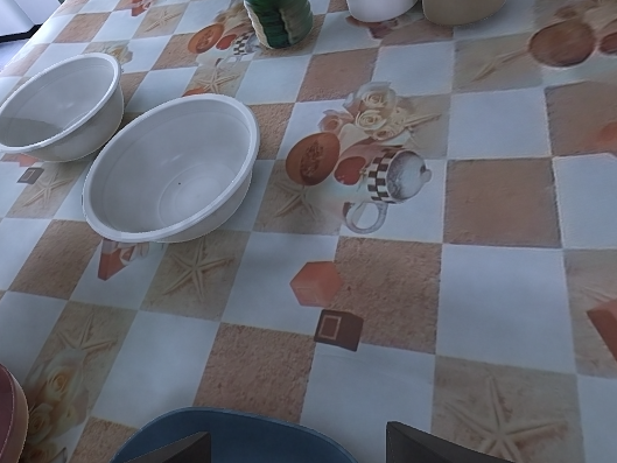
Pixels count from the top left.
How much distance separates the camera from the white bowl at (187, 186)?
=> 336 mm
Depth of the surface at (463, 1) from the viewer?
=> 333 mm
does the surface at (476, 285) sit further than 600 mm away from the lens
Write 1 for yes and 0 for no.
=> 0
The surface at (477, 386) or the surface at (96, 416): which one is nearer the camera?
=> the surface at (477, 386)
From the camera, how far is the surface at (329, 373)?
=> 228 mm
